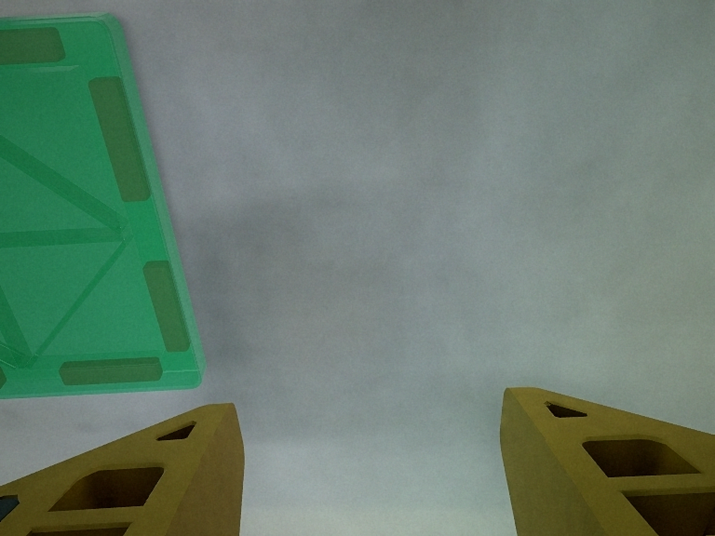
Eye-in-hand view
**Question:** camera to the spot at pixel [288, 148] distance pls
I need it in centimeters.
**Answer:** 9.9cm

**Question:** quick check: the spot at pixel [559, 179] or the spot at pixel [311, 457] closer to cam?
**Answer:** the spot at pixel [559, 179]

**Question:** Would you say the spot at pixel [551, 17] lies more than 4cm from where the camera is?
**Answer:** yes

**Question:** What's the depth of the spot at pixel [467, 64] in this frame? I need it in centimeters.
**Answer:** 9.2cm

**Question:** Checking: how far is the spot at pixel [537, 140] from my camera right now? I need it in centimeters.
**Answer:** 10.0cm

